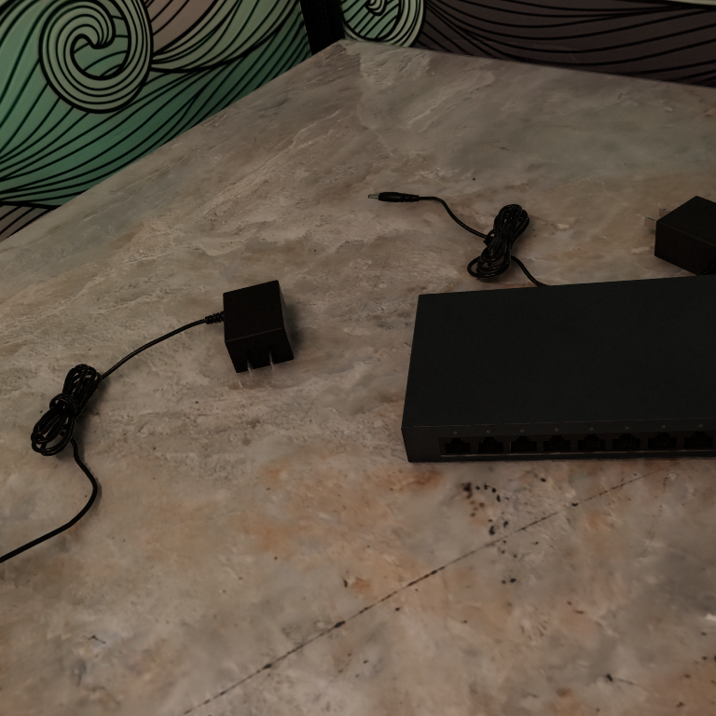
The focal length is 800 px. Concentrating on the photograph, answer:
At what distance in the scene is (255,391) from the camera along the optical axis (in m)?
0.45

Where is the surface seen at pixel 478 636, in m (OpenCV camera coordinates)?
(0.047, 0.109, 0.315)

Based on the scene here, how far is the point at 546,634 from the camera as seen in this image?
0.31 m

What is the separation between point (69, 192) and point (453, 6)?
40.0 cm

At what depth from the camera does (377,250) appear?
0.53 metres

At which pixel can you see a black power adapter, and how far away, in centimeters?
[265, 316], 45.7 centimeters

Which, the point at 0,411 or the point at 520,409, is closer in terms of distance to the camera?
the point at 520,409

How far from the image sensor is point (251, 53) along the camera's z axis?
0.83 metres

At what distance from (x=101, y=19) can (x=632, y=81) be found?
0.45 meters

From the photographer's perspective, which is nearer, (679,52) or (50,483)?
(50,483)

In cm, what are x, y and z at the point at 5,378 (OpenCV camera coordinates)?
(-22.1, 1.3, 50.3)

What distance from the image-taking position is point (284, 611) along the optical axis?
340mm

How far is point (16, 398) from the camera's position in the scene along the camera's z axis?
0.48 metres

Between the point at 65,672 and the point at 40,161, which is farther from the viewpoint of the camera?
the point at 40,161

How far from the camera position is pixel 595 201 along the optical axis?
0.53 meters

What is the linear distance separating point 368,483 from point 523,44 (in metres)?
0.52

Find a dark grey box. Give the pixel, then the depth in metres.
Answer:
(471, 368), 0.390 metres

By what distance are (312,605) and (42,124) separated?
21.03 inches

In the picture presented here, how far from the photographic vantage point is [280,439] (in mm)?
417
